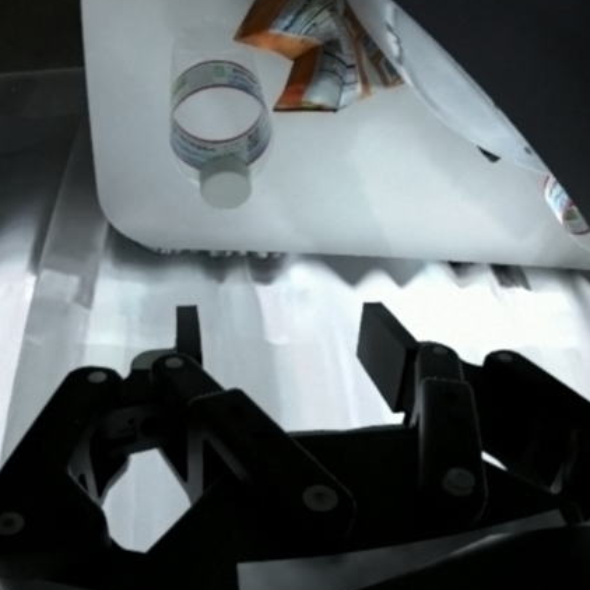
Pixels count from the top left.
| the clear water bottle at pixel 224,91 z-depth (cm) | 26 |
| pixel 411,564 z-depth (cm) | 7 |
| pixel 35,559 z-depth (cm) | 6 |
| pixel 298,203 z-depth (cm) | 53 |
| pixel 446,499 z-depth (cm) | 8 |
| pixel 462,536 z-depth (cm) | 7 |
